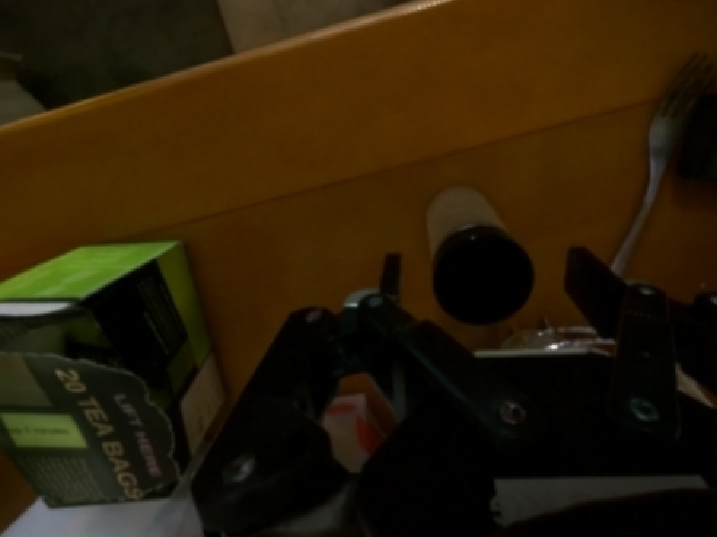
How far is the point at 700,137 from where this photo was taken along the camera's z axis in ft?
0.585

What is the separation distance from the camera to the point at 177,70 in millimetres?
1057

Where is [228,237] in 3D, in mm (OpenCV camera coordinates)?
(-82, -24, 267)

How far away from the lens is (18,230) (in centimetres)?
28.6

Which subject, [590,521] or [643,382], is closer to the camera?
[590,521]

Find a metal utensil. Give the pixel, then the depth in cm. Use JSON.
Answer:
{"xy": [663, 134], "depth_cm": 19.1}

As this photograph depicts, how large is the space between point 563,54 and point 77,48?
1.319 metres

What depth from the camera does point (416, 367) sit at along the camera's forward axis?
3.57 inches

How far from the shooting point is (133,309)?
8.94 inches

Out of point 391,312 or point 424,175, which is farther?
point 424,175

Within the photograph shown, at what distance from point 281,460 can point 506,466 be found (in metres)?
0.041

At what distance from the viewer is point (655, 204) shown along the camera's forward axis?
0.213 meters

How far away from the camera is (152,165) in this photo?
0.251 m

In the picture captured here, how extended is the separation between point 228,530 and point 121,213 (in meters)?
0.248

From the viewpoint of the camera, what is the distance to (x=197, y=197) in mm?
257

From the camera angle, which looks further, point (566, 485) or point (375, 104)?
point (375, 104)

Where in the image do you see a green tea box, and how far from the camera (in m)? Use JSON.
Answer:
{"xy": [79, 377], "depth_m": 0.202}

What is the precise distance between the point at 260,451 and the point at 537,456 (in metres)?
0.051

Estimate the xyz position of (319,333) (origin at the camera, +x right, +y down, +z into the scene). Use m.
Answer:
(-0.009, 0.017, 0.110)
